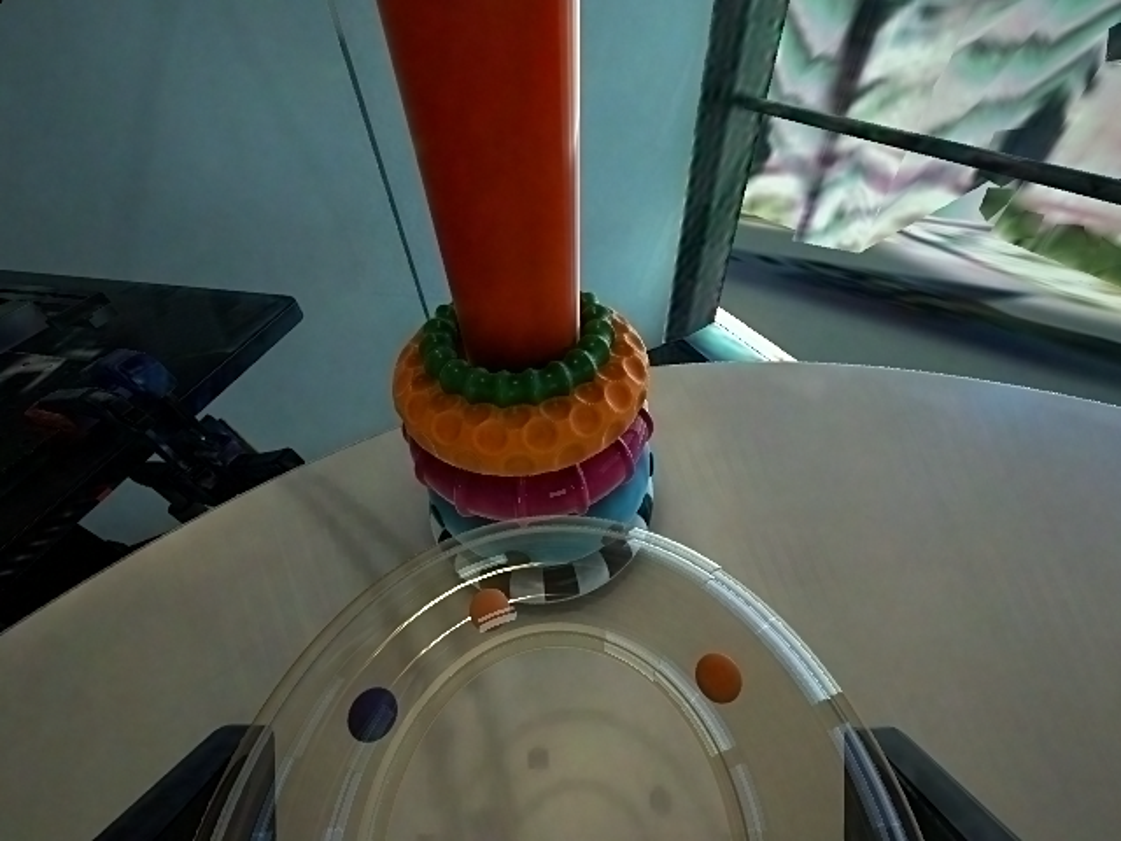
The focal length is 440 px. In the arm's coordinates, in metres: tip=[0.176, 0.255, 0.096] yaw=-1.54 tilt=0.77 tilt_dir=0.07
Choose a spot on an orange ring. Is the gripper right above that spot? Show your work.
Orange ring: pixel (601, 400)
Going straight down, the gripper lands at: (571, 783)
Offset right in the image ≈ 0.012 m
Offset up in the image ≈ 0.081 m
Image right, in the arm's axes = (cos(yaw), sin(yaw)) = (cos(-1.54), sin(-1.54)) = (0.031, -1.000)
Image up, in the arm's axes = (-sin(yaw), cos(yaw)) = (1.000, 0.031)
Move = offset right · image right + offset up · image up = 0.012 · (0.031, -1.000) + 0.081 · (1.000, 0.031) = (0.081, -0.009) m
Goal = tip + move = (0.176, 0.255) + (0.081, -0.009) = (0.257, 0.246) m
Distance to move = √(0.081² + (-0.009)²) = 0.081 m
Lined up (within 0.02 m)? 0.081 ≥ 0.02, so no
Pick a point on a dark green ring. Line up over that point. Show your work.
Dark green ring: pixel (444, 351)
Going straight down, the gripper lands at: (571, 783)
Offset right in the image ≈ -0.035 m
Offset up in the image ≈ 0.094 m
Image right, in the arm's axes = (cos(yaw), sin(yaw)) = (cos(-1.54), sin(-1.54)) = (0.031, -1.000)
Image up, in the arm's axes = (-sin(yaw), cos(yaw)) = (1.000, 0.031)
Move = offset right · image right + offset up · image up = -0.035 · (0.031, -1.000) + 0.094 · (1.000, 0.031) = (0.093, 0.038) m
Goal = tip + move = (0.176, 0.255) + (0.093, 0.038) = (0.269, 0.293) m
Distance to move = √(0.093² + 0.038²) = 0.100 m
Lined up to begin with (within 0.02 m)? 0.100 ≥ 0.02, so no
